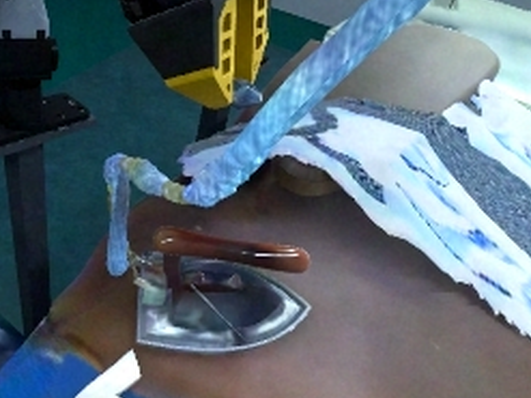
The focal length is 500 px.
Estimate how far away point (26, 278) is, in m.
0.905
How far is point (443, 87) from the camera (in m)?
0.890
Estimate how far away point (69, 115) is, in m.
0.736
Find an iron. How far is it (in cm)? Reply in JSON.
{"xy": [218, 306], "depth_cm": 51.8}
